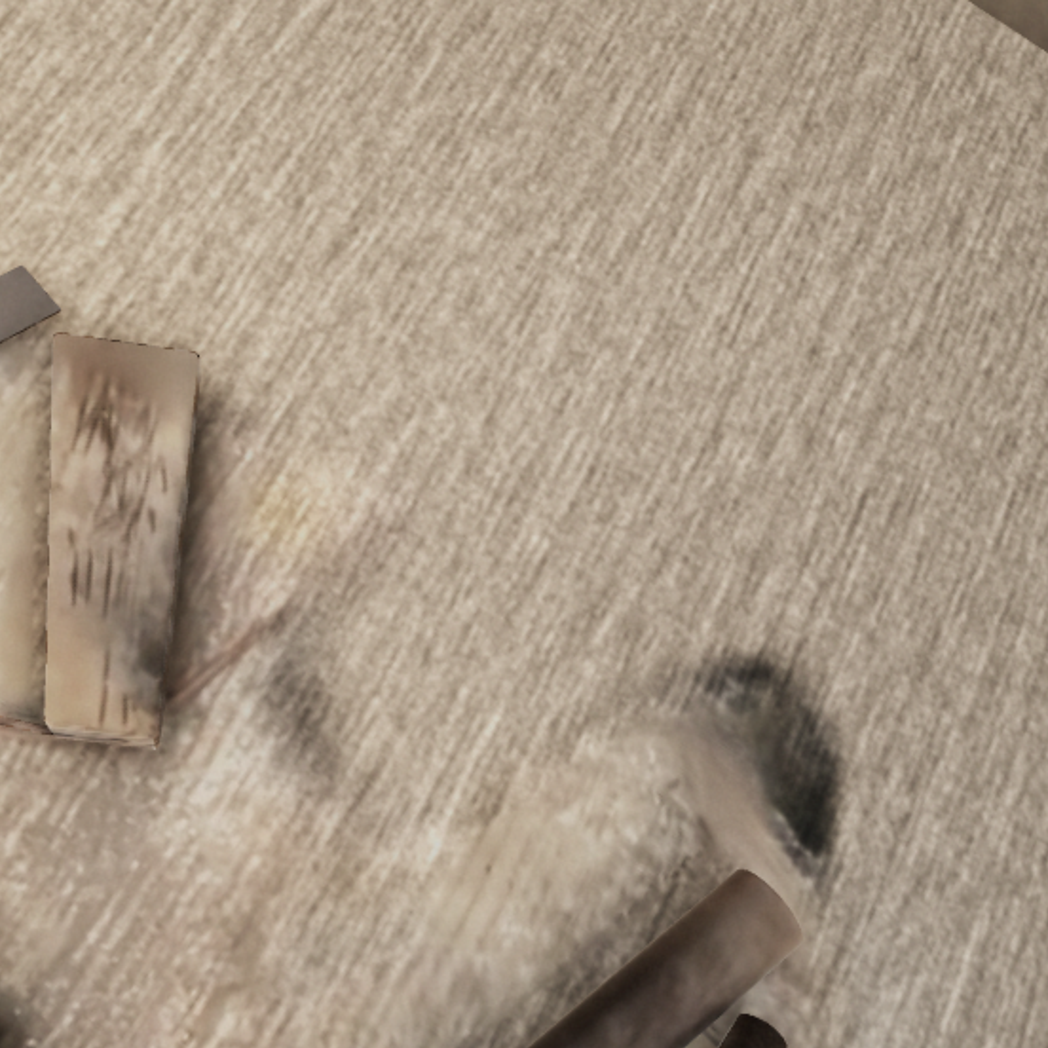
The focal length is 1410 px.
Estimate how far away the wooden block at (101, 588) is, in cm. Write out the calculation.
True size ≈ 19.7 cm
Opposite edges: (86, 740), (128, 342)
Size in pixels = √((128 − 86)² + (740 − 342)²) = 400 px
Distance from the camera = focal length × true size / size in pixels = 1410 × 19.7 / 400 = 69.4 cm
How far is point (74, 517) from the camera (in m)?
0.661
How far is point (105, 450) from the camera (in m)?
0.674
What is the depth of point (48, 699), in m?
0.633
